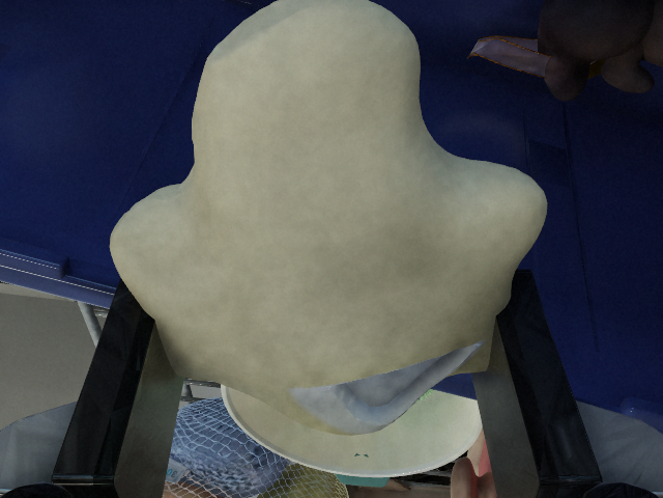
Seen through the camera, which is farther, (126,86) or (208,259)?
(126,86)

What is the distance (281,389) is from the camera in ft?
0.305

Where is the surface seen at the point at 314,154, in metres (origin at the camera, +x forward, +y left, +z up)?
(0.072, 0.002, 0.011)

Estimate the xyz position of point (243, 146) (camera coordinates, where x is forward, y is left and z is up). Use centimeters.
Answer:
(7.2, 1.0, 1.1)

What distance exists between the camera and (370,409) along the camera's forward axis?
99mm

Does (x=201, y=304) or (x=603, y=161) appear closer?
(x=201, y=304)

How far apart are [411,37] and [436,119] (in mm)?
158

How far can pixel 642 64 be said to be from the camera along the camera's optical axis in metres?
0.234

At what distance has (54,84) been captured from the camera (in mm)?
193

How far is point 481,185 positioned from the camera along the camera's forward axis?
82 mm

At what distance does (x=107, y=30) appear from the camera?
0.215 meters

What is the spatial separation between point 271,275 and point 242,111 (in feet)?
0.068

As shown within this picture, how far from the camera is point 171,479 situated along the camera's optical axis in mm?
368

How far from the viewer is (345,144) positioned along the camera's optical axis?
0.072 m

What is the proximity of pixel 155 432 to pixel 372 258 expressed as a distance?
4.1cm

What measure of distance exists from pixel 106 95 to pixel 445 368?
146mm

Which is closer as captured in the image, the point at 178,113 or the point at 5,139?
the point at 5,139

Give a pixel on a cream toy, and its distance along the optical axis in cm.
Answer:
(307,130), 7.1 cm
